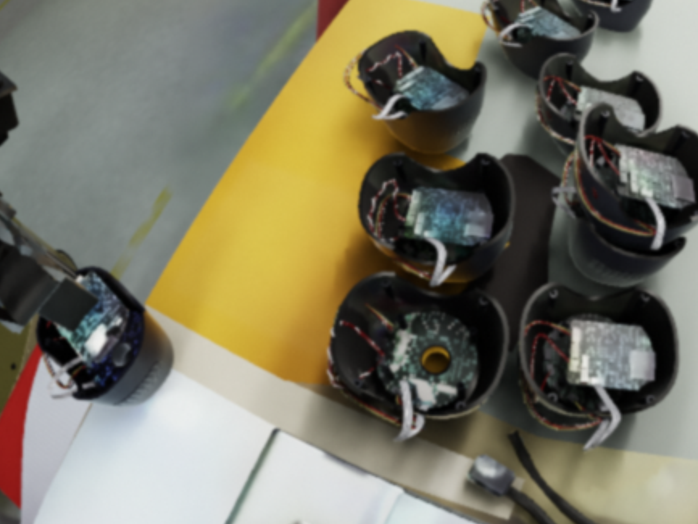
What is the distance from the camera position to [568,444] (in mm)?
260

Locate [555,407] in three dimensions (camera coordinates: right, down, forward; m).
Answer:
(0.101, 0.070, 0.229)

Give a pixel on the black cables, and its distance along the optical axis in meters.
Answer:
(497, 474), 0.246 meters

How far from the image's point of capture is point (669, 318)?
0.758 ft

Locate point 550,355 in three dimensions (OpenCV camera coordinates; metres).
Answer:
(0.112, 0.051, 0.266)

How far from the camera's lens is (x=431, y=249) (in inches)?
12.01

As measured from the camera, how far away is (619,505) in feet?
0.786

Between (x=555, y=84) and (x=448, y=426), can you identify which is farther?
(x=555, y=84)

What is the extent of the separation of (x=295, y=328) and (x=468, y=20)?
12.21 inches

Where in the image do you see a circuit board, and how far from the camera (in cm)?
(95, 339), 23.6 cm

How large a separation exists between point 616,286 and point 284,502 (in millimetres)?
238

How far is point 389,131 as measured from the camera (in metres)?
0.369

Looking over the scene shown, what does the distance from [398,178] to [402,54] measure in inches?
4.45

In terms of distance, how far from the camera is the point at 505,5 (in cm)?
37.9

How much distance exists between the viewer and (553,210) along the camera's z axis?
32.1cm

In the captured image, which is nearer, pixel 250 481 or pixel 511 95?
pixel 250 481

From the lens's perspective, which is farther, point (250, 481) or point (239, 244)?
point (239, 244)

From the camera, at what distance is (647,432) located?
10.01 inches

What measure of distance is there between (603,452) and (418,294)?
0.470 feet
